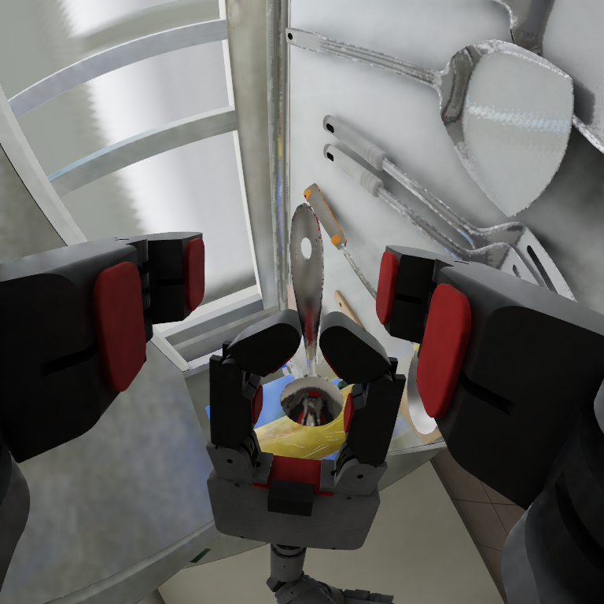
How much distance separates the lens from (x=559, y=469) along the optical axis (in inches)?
1.21

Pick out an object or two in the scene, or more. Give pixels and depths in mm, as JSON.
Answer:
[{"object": "silver solid spatula", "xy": [521, 104], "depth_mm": 102}, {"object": "slotted turner", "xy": [484, 237], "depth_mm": 182}, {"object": "small silver ladle", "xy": [313, 404], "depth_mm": 331}]

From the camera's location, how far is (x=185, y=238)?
0.13 m

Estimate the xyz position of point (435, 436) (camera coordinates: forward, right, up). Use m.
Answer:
(0.346, 0.177, -0.178)

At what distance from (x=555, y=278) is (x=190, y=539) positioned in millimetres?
498

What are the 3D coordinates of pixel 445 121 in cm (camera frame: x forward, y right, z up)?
(16.5, 9.8, 12.4)

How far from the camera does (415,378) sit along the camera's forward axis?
332mm

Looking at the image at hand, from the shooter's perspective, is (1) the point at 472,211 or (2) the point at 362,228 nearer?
(1) the point at 472,211

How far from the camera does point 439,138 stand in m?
0.19

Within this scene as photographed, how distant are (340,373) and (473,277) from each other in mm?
158

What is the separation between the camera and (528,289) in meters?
0.07

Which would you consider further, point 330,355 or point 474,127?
point 330,355

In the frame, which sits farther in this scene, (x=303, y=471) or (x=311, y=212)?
(x=303, y=471)

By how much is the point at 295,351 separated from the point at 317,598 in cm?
39.6

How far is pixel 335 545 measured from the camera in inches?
10.60

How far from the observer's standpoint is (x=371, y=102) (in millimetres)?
233

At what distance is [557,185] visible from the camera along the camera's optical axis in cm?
11.7

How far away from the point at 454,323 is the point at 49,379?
0.09 m
